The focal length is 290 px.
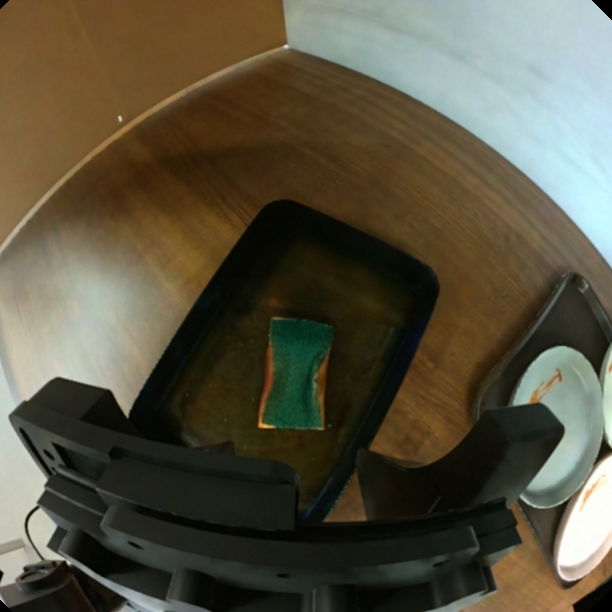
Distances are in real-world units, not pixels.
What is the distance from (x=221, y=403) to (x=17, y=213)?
51.0 centimetres

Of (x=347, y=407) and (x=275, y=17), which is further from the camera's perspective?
(x=275, y=17)

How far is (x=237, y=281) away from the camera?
0.926 feet

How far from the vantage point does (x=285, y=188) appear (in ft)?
1.091

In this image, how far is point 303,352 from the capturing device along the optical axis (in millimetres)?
240

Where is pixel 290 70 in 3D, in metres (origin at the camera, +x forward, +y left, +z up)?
(0.442, 0.027, 0.465)

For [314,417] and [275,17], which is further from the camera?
[275,17]

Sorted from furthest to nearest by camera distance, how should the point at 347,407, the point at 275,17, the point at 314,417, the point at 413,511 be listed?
the point at 275,17
the point at 347,407
the point at 314,417
the point at 413,511

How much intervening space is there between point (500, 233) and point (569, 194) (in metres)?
0.195

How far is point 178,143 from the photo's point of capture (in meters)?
0.369

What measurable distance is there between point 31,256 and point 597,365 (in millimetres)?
860

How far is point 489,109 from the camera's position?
0.327m

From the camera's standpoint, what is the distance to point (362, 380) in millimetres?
254

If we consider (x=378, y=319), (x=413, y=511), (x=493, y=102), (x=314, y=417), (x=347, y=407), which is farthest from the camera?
(x=493, y=102)

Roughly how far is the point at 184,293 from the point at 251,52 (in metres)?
0.554

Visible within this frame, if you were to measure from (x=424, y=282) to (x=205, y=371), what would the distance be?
223 millimetres

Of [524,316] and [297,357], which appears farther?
[524,316]

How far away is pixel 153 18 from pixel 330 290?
0.536 m

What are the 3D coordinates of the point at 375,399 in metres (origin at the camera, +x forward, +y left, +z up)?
(0.245, -0.062, -0.083)

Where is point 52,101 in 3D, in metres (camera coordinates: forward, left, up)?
(0.247, 0.396, 0.322)

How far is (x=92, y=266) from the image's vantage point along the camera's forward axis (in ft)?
0.989

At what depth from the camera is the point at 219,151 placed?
358 mm

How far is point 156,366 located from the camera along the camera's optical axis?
0.220 meters
